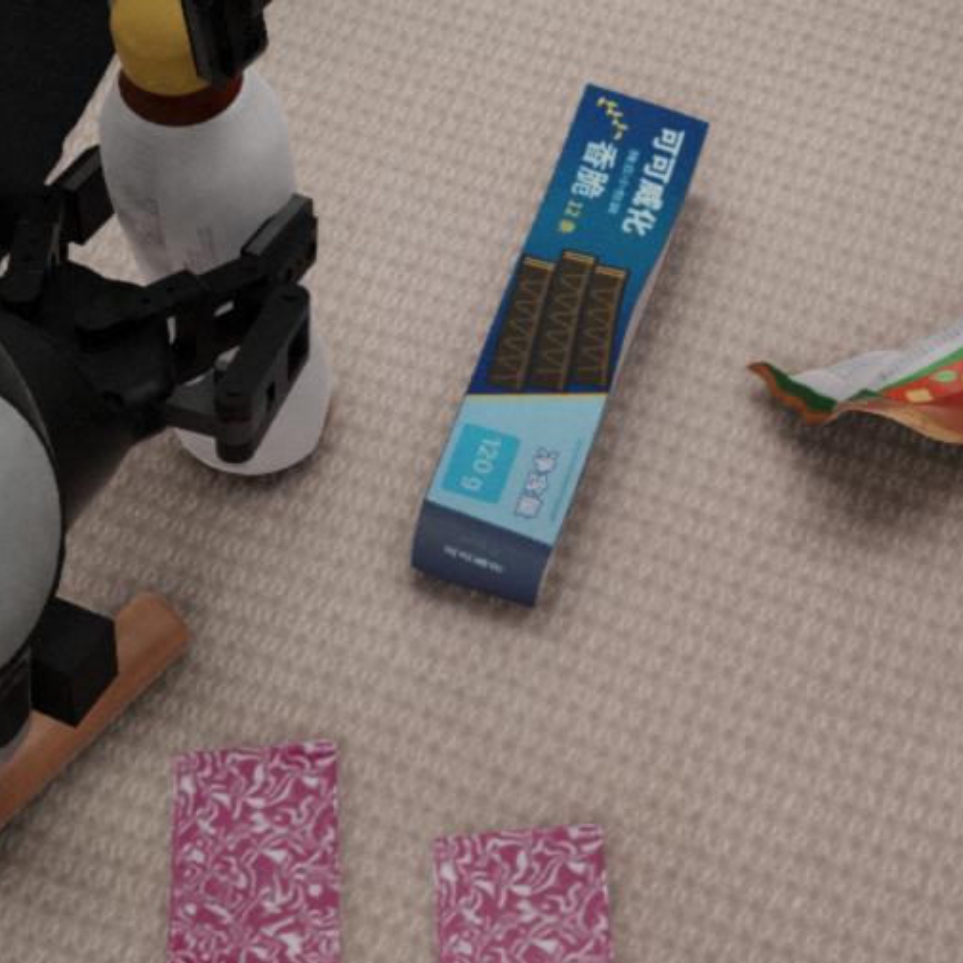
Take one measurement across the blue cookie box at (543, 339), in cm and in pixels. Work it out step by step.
Real size ≈ 5.0 cm
Opposite edges: (493, 321), (621, 368)
Size in pixels = √((621 − 493)² + (368 − 321)²) = 136 px
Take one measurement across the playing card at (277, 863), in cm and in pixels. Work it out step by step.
Real size ≈ 5.8 cm
Opposite edges: (172, 863), (339, 863)
Size in pixels = 339 − 172 = 167 px
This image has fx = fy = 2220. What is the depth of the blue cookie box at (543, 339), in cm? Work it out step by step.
Depth = focal length × real size ÷ size in pixels = 2220 × 5.0 ÷ 136 = 81.6 cm
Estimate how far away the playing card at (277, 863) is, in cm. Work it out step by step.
Depth = focal length × real size ÷ size in pixels = 2220 × 5.8 ÷ 167 = 77.1 cm
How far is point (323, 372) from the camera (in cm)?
81.6
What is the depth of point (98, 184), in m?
0.733
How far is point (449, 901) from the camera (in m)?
0.749
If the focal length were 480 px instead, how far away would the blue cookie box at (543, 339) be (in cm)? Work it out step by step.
Depth = focal length × real size ÷ size in pixels = 480 × 5.0 ÷ 136 = 17.6 cm
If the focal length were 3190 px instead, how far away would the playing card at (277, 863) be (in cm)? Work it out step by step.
Depth = focal length × real size ÷ size in pixels = 3190 × 5.8 ÷ 167 = 110.8 cm
